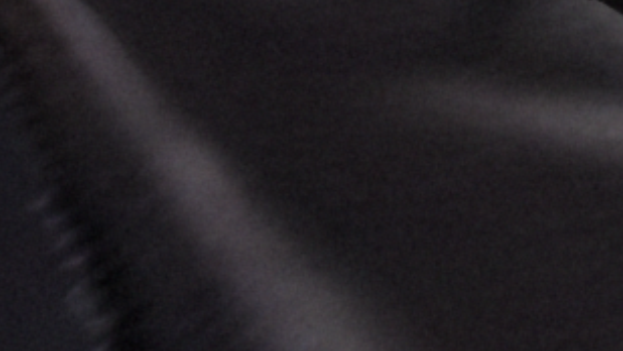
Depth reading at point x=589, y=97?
Roughly 0.287 m
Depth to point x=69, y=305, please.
Roughly 0.277 m
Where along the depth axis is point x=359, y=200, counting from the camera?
Roughly 0.281 m
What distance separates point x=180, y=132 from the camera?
Roughly 0.281 m
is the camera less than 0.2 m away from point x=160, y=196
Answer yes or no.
No
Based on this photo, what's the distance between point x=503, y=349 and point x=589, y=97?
Roughly 0.035 m
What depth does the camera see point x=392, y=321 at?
Roughly 0.275 m
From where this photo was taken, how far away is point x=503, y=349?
Roughly 0.275 m
